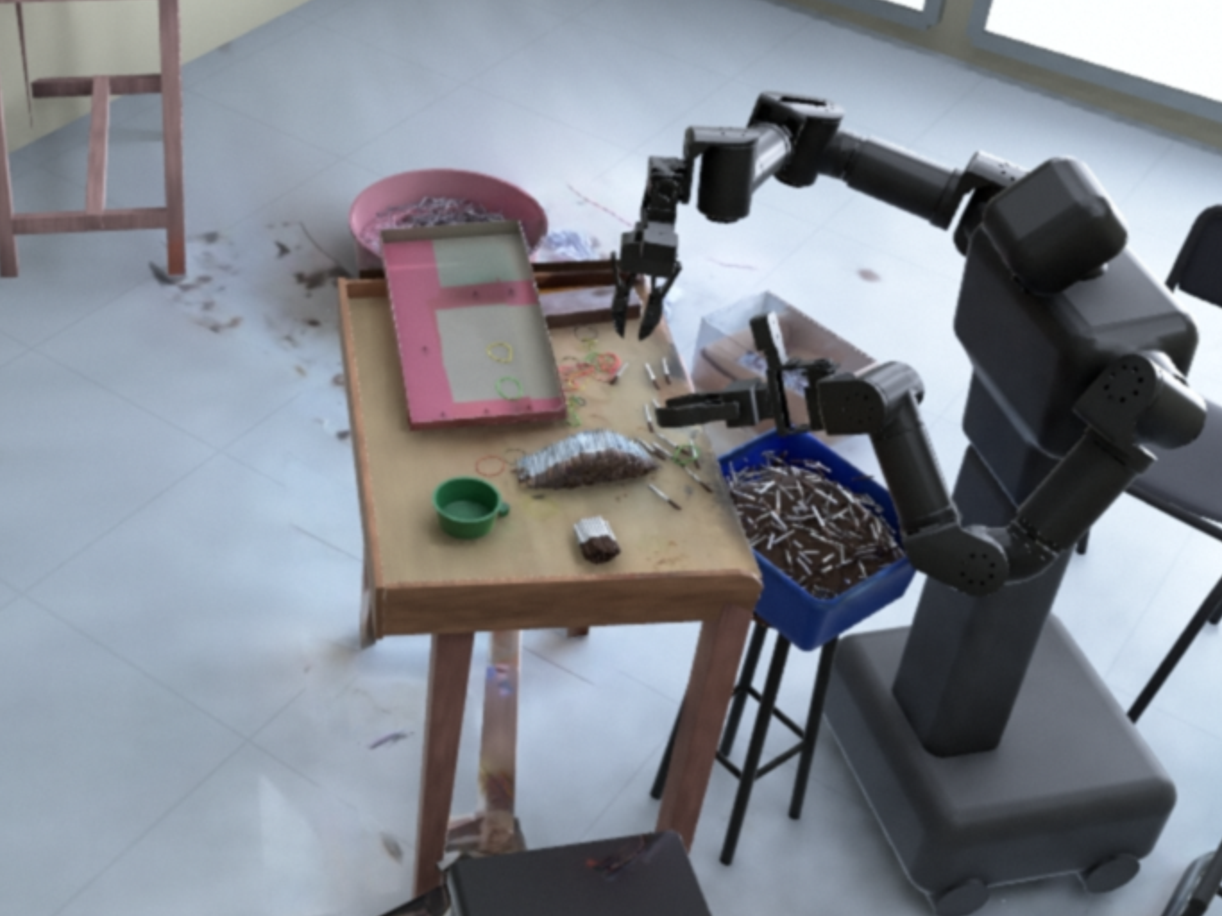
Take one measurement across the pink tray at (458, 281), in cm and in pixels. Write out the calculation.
Physical size ~ 24.9 cm
Opposite edges: (395, 336), (543, 312)
Size in pixels = sqrt((543 - 395)**2 + (336 - 312)**2) = 150 px
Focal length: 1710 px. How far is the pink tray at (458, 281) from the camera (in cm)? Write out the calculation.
Depth = focal length * physical size / size in pixels = 1710 * 24.9 / 150 = 283.9 cm
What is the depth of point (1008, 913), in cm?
296.4
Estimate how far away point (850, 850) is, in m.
3.050
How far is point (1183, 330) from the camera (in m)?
2.269
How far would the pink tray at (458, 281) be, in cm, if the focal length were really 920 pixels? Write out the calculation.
Depth = focal length * physical size / size in pixels = 920 * 24.9 / 150 = 152.7 cm
